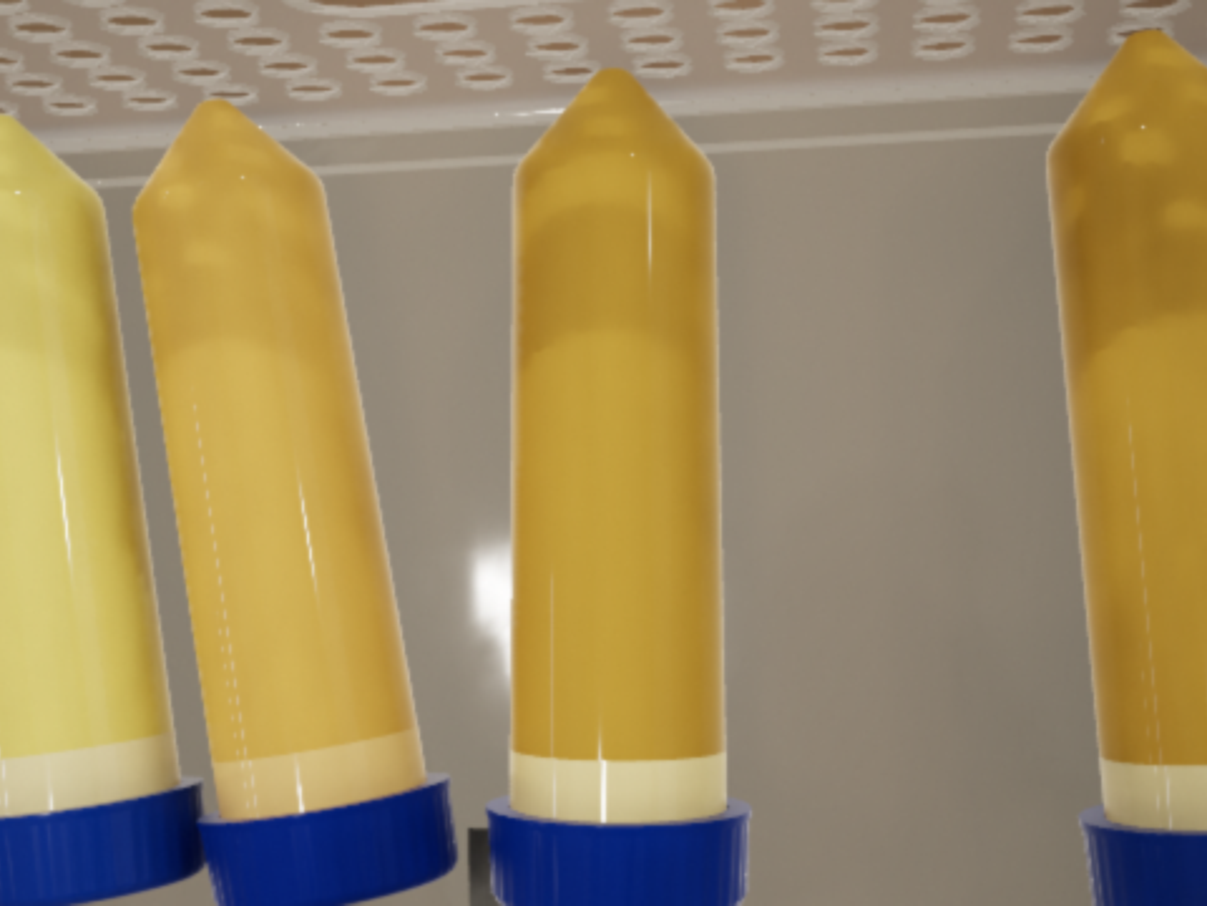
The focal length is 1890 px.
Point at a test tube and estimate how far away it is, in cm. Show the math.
Location: (607, 592)
Edge pixels: (618, 68), (618, 822)
Size in pixels = 822 - 68 = 754 px
Real size ≈ 9.7 cm
Distance = focal length * real size / size in pixels = 1890 * 9.7 / 754 = 24.3 cm
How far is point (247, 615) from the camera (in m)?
0.244
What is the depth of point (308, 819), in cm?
23.8
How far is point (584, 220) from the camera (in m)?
0.238
